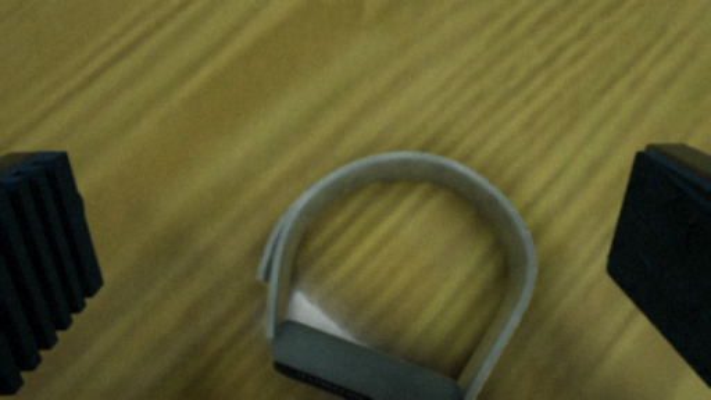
fingertips—the light grey band watch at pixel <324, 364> distance? Reply in plain English. About 4.7 centimeters.
The spot at pixel <508, 177>, left or right of the fingertips, and how much? Reply in plain English. It's 4.8 centimeters to the right.
what's the side-to-side gap from the fingers to the spot at pixel <181, 213>
Reply in plain English. I'd say 5.0 centimeters to the left.
Relative to my gripper, is the spot at pixel <458, 174> on the left or the right? Reply in plain English. Right!
How much more forward travel do the fingers need to be level with the spot at pixel <508, 177>? Reply in plain English. Estimated 6.2 centimeters.
